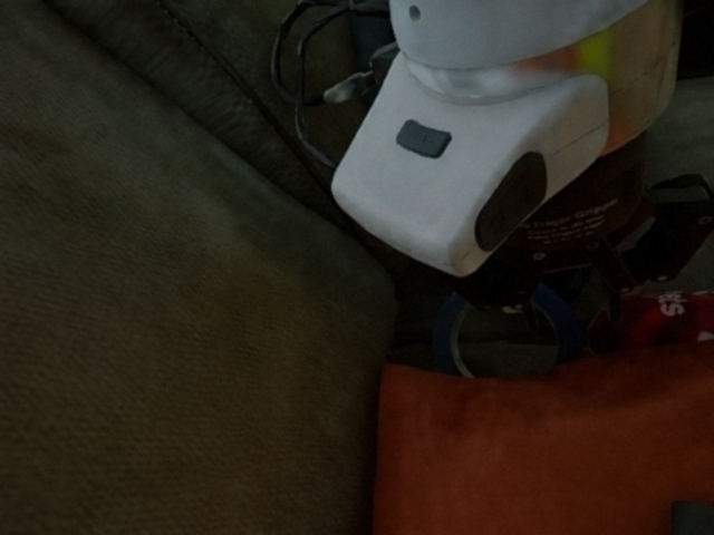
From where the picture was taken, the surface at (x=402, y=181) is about 14.8 centimeters away.
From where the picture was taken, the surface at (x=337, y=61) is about 37.0 centimeters away.
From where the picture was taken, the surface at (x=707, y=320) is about 31.1 centimeters away.
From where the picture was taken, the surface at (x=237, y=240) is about 27.2 centimeters away.
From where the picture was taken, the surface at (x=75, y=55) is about 26.5 centimeters away.
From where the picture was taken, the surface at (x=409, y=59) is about 15.2 centimeters away.
